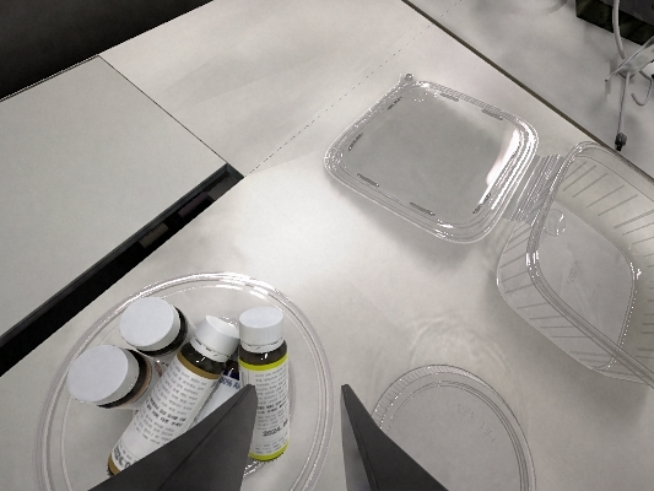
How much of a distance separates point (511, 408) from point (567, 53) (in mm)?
482

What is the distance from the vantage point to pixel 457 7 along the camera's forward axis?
425 mm

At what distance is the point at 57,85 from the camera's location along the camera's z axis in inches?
9.92

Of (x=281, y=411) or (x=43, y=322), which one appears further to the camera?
(x=43, y=322)

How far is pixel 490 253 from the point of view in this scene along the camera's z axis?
28.4 centimetres

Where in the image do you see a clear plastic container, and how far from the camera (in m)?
[438,171], 0.270 m

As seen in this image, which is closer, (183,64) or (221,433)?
(221,433)

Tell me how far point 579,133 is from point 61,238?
1.725 feet

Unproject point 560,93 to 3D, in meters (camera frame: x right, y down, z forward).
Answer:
(0.294, -0.191, 0.401)

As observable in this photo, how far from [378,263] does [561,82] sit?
37.9 centimetres

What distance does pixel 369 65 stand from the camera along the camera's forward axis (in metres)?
0.343

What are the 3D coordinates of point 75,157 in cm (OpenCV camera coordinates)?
(-18.8, -6.5, 23.3)

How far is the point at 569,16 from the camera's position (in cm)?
48.4

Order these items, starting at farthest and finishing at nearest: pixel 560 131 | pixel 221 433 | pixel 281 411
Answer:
pixel 560 131 → pixel 281 411 → pixel 221 433

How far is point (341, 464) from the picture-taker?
197 millimetres

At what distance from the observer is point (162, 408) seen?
14.0cm

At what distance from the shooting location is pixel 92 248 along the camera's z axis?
212 millimetres

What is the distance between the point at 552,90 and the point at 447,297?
0.335 meters
